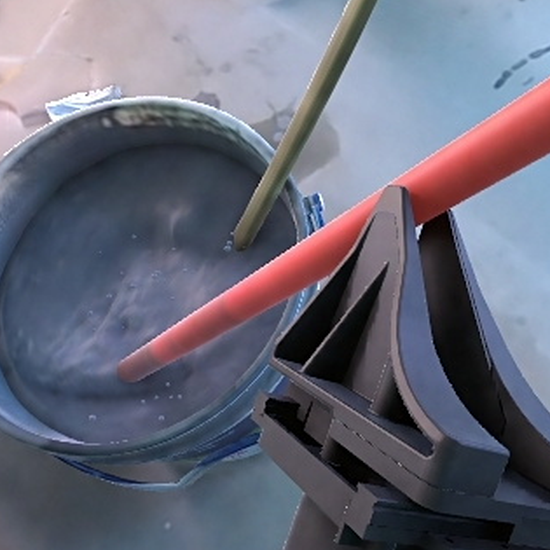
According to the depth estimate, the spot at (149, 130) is 57.2 centimeters from the camera.
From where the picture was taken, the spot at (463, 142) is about 20.8 centimeters away.
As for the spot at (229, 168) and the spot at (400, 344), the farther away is the spot at (229, 168).
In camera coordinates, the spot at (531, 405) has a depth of 19.0 centimeters.
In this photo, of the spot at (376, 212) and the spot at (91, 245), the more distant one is the spot at (91, 245).
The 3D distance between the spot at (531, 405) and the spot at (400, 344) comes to 5.1 centimeters.
